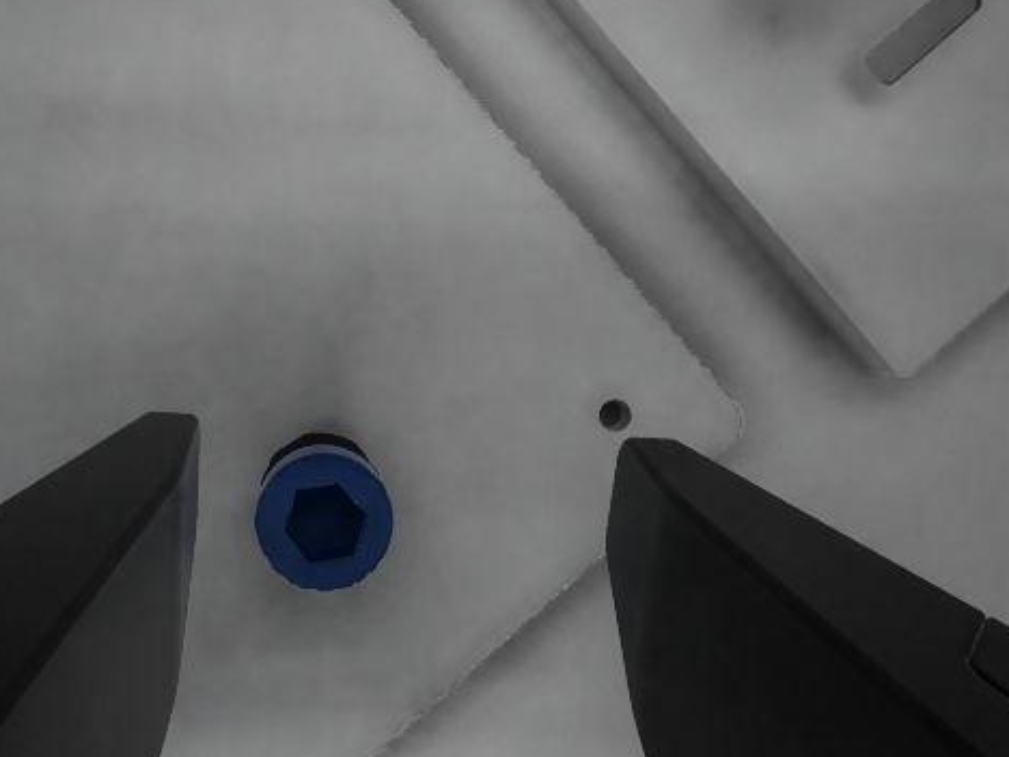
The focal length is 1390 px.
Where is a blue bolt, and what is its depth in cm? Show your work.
Position in the image: (337, 540)
Opposite edges: (324, 444), (324, 590)
Span in pixels = 590 - 444 = 146 px
Physical span: about 1.3 cm
Distance from the camera = focal length * physical span / span in pixels = 1390 * 1.3 / 146 = 12.4 cm
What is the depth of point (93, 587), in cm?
7.3
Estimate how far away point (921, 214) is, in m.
0.148
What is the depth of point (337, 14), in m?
0.146
